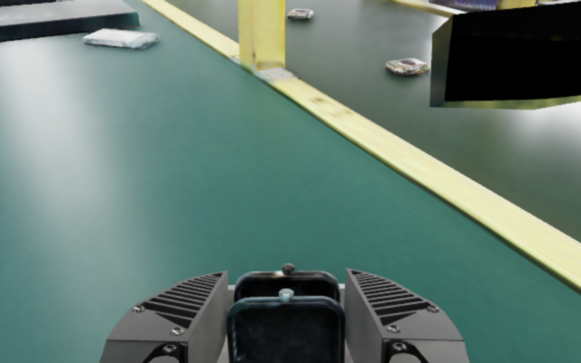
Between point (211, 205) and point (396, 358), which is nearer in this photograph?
point (396, 358)

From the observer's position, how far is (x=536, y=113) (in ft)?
1.557

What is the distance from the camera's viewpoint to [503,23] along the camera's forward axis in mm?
17

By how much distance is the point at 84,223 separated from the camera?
30.9 cm

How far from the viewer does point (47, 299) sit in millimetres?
252

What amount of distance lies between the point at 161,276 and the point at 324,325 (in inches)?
4.37

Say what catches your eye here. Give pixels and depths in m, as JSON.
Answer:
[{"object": "small white packet", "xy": [106, 39], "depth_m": 0.641}]

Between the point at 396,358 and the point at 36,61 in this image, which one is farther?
the point at 36,61

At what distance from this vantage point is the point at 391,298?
0.162 meters

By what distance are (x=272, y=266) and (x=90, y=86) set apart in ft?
1.152

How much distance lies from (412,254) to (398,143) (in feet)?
0.442

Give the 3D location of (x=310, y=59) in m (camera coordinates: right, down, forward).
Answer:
(0.026, -0.155, 0.620)

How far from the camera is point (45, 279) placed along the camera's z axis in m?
0.265

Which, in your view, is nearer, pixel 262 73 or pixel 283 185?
pixel 283 185

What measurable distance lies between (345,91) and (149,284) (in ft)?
1.088

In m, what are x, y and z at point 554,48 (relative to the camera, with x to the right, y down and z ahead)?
(0.010, -0.005, 0.019)

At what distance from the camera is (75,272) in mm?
270

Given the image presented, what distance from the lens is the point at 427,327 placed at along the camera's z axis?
5.48 inches
